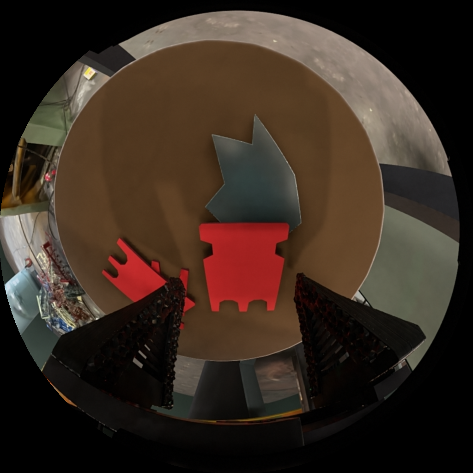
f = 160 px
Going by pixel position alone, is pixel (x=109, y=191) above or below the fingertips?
In the frame, pixel (x=109, y=191) is above the fingertips.
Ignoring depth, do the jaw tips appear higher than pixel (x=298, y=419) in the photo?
Yes.
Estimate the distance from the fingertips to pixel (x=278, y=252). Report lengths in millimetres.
The Euclidean distance from the gripper fingertips to pixel (x=278, y=252) is 32 millimetres.
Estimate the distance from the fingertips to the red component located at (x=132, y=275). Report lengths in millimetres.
The Euclidean distance from the gripper fingertips to the red component located at (x=132, y=275) is 83 millimetres.
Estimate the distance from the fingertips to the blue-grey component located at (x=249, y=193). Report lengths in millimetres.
The Euclidean distance from the gripper fingertips to the blue-grey component located at (x=249, y=193) is 54 millimetres.
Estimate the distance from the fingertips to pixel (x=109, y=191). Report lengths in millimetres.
The Euclidean distance from the gripper fingertips to pixel (x=109, y=191) is 108 millimetres.
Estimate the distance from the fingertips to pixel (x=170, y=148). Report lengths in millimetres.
The Euclidean distance from the gripper fingertips to pixel (x=170, y=148) is 90 millimetres.
